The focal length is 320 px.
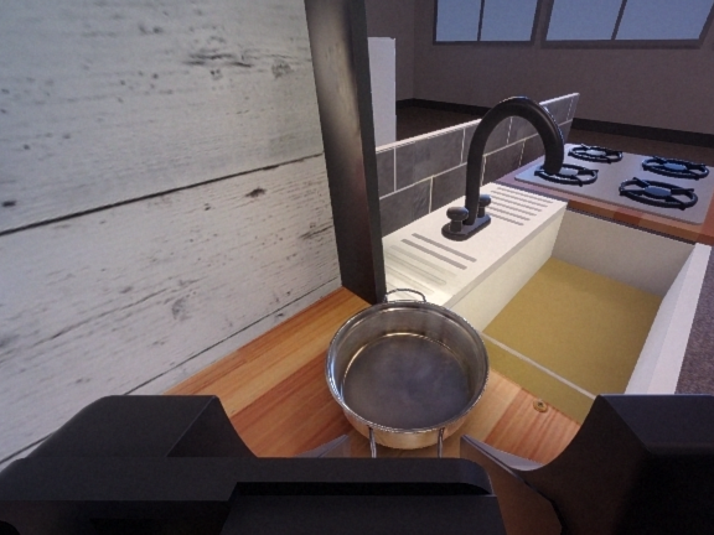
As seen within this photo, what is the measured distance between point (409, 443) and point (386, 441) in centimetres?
1.2

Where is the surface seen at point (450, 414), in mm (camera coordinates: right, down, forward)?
(57, 87, 185)

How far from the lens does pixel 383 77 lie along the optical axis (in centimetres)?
102.3

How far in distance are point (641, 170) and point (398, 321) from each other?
547 mm

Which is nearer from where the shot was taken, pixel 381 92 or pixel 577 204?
pixel 577 204

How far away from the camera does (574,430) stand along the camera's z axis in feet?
0.552

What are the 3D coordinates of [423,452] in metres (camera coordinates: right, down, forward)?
(0.037, 0.100, 0.171)

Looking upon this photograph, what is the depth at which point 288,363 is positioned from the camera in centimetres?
23.2

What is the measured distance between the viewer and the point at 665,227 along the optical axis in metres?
0.345

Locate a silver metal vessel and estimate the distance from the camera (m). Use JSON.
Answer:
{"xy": [374, 362], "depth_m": 0.223}

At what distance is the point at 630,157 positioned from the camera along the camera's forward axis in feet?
1.754

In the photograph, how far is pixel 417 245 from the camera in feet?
1.133

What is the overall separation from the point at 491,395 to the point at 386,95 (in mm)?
1078

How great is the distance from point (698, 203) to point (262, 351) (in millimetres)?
553

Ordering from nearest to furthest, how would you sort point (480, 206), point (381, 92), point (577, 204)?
point (480, 206) → point (577, 204) → point (381, 92)

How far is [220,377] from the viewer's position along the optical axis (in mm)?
229

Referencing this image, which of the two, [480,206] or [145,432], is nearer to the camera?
[145,432]

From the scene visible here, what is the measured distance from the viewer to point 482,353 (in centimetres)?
18.5
